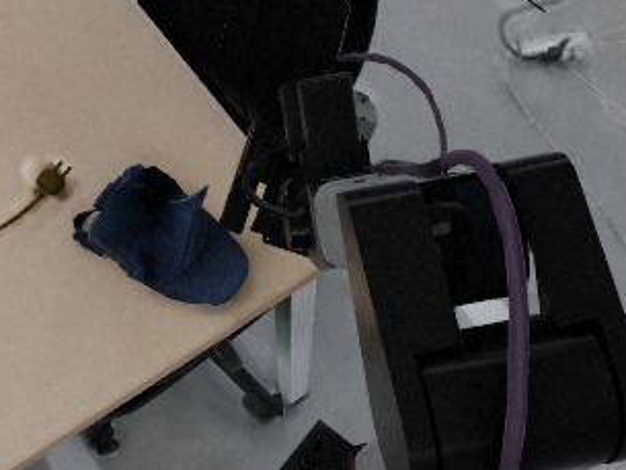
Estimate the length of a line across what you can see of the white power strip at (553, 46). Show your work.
Actual span ≈ 19.0 cm
Edges: (517, 49), (588, 45)
Span in pixels = √((588 - 517)² + (49 - 45)²) = 71 px
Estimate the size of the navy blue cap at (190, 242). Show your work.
Actual span ≈ 21.3 cm
Edges: (100, 194), (248, 274)
Span in pixels = √((248 - 100)² + (274 - 194)²) = 168 px
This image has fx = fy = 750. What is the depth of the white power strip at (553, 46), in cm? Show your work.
Distance = focal length × actual span / span in pixels = 750 × 19.0 / 71 = 200.7 cm
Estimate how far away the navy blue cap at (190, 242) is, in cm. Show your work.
Distance = focal length × actual span / span in pixels = 750 × 21.3 / 168 = 95.1 cm
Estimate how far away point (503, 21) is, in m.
2.076
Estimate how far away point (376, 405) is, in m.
0.308
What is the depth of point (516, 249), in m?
0.248
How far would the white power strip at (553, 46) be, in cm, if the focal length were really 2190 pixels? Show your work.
Distance = focal length × actual span / span in pixels = 2190 × 19.0 / 71 = 586.1 cm
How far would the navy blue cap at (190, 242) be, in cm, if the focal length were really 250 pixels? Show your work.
Distance = focal length × actual span / span in pixels = 250 × 21.3 / 168 = 31.7 cm
